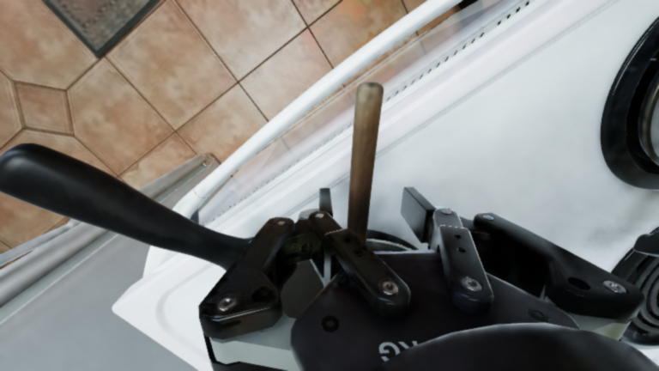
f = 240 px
Say whether I should move up or down, in my camera's view, to point at the surface at [597, 259].
down
How far ahead, along the approach direction, is the surface at [197, 316] from the gripper fingers? Give it in centimeters.
5.1
How far must the fingertips go to be at the surface at [559, 9]? Give it in centimeters.
20.6
How far does the surface at [597, 259] sit to either side of the jaws? Give it in centimeters.
right: 29.5
How deep is the surface at [597, 259] relative to the fingertips, in the gripper's pointing direction? Give it in centimeters.
5.9
Is the surface at [197, 316] rightward of where the gripper currently is? Answer yes or no.
no
